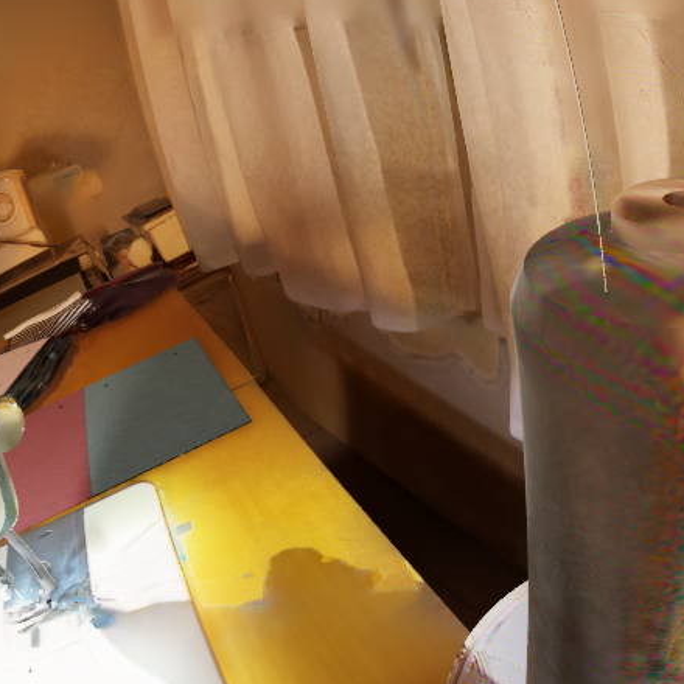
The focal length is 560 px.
Can you see whether the surface at (610,484) or the surface at (75,521) is farther from the camera?
Answer:
surface at (75,521)
Can you see whether the surface at (150,569) or the surface at (25,364) is farther from the camera?
Answer:
surface at (25,364)
I need the actual distance from the surface at (75,521) to the surface at (561,644), not the on-screen one. Use inches. Digits only.
Answer:
13.7
